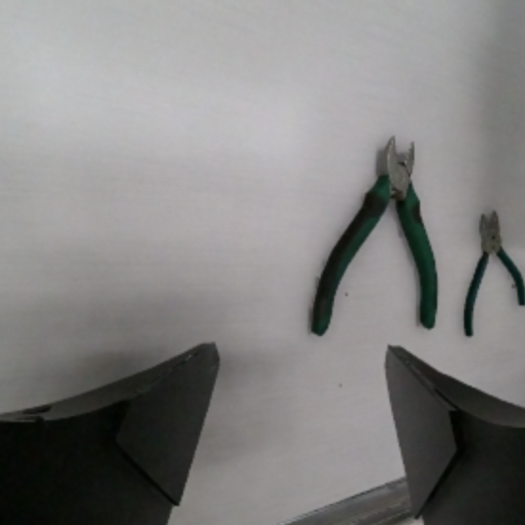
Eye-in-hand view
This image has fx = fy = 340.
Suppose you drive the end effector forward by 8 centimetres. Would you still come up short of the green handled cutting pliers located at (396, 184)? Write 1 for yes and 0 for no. 1
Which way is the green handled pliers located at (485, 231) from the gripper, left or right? right
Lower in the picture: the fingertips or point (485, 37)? the fingertips
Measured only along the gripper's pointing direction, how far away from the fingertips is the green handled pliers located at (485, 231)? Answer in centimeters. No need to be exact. 19
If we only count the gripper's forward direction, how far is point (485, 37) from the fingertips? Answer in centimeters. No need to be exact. 28
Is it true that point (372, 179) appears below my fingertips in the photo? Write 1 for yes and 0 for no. 0
